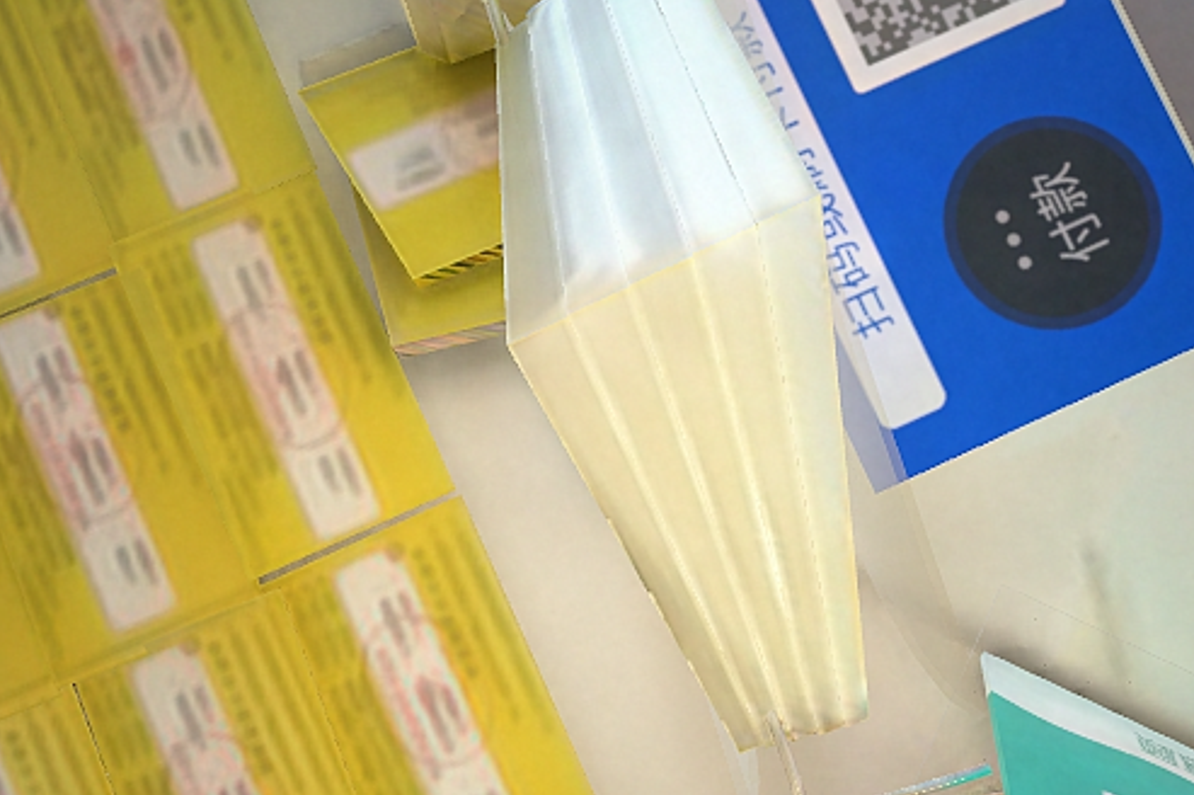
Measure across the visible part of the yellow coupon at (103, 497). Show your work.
Real size ≈ 8.8 cm
Endpoints: (30, 308), (157, 634)
Size in pixels = √((157 - 30)² + (634 - 308)²) = 350 px
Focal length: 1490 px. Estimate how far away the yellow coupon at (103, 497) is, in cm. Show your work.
Distance from the camera = focal length · real size / size in pixels = 1490 · 8.8 / 350 = 37.5 cm
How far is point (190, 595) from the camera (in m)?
0.36
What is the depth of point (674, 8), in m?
0.25
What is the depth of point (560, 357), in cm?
20.6
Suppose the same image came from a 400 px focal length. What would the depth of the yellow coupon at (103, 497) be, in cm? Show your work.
Distance from the camera = focal length · real size / size in pixels = 400 · 8.8 / 350 = 10.1 cm
